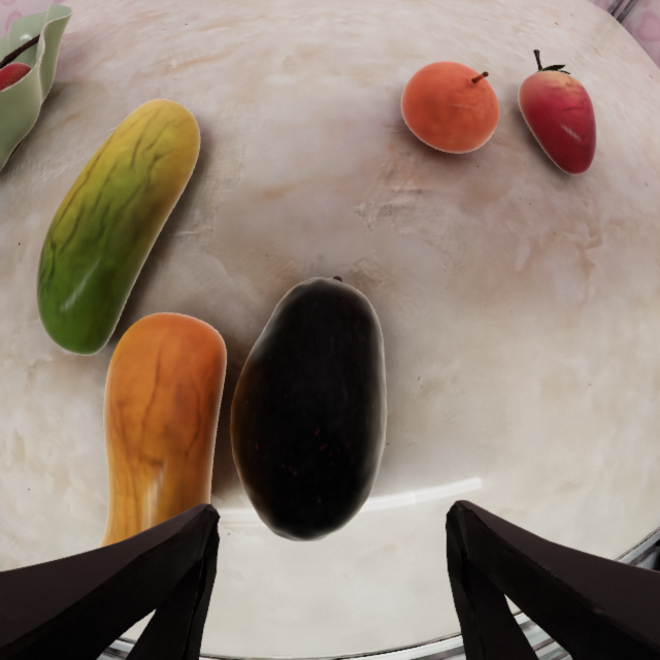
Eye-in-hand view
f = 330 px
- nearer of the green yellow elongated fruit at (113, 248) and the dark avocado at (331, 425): The dark avocado.
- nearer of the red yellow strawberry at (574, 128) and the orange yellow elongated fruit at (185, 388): The orange yellow elongated fruit.
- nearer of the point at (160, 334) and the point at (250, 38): The point at (160, 334).
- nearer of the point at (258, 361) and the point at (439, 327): The point at (258, 361).
